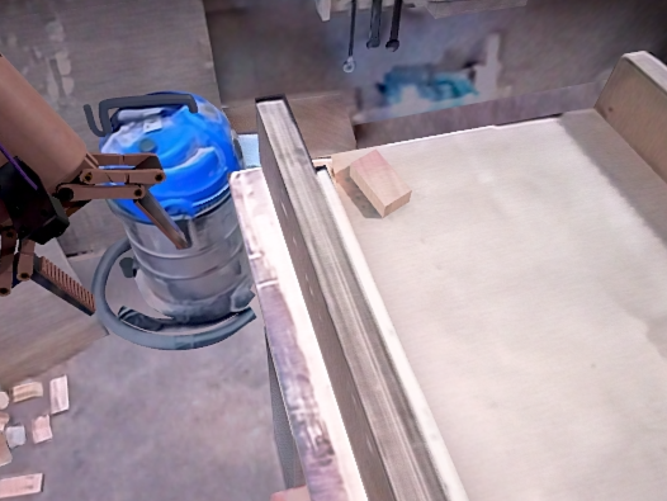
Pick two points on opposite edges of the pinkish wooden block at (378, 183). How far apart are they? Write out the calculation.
Real size ≈ 4.9 cm
Edges: (365, 194), (394, 171)
Size in the image = sqrt((394 - 365)^2 + (194 - 171)^2) = 37 px
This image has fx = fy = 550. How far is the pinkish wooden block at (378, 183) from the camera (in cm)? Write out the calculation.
Depth = focal length * real size / size in the image = 550 * 4.9 / 37 = 72.8 cm
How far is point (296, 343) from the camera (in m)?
0.591
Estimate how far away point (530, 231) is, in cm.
69.1
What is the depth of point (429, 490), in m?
0.396
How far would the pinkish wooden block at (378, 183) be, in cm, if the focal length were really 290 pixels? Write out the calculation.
Depth = focal length * real size / size in the image = 290 * 4.9 / 37 = 38.4 cm
